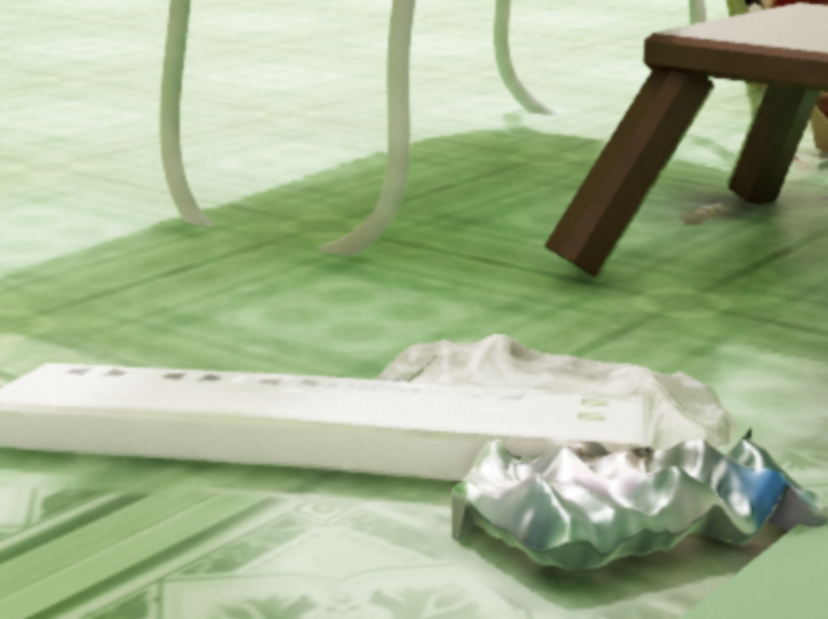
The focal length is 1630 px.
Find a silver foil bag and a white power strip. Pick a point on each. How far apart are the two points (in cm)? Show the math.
Silver foil bag: pixel (508, 498), depth ≈ 74.5 cm
White power strip: pixel (69, 399), depth ≈ 84.0 cm
Offset across the image ≈ 22.7 cm
Depth offset = 84.0 - 74.5 = 9.5 cm
Distance = √(offset across the image² + depth offset²) = √(22.7² + 9.5²) = 24.6 cm
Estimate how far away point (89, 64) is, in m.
1.934
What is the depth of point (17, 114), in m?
1.654
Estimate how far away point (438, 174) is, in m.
1.436
